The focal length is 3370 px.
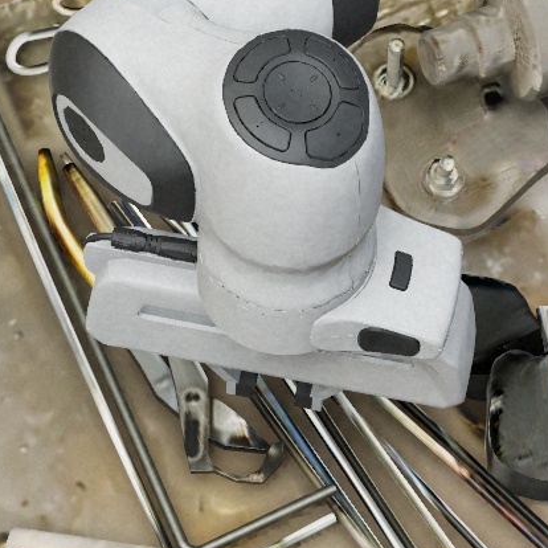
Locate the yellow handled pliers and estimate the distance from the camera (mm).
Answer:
(171, 383), 1928 mm

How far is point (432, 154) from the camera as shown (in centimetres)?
200.2

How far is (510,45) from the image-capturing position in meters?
1.940

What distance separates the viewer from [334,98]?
1548 millimetres

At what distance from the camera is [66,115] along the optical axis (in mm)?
1628

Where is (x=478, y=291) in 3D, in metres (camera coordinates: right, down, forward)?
(0.119, 0.010, 1.952)

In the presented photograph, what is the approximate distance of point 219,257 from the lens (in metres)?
1.633

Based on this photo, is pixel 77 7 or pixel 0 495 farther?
pixel 77 7

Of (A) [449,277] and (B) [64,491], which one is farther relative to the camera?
(B) [64,491]

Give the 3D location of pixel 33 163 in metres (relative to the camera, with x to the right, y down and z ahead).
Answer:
(-0.143, -0.066, 2.001)

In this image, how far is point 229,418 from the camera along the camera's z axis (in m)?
1.920

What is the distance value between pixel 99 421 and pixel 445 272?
0.319 meters

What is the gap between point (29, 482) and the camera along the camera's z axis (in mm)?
1901

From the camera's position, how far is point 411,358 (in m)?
1.688

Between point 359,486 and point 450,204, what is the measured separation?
7.57 inches

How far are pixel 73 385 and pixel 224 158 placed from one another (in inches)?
16.00

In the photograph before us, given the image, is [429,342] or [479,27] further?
[479,27]

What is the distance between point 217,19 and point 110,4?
0.052 m
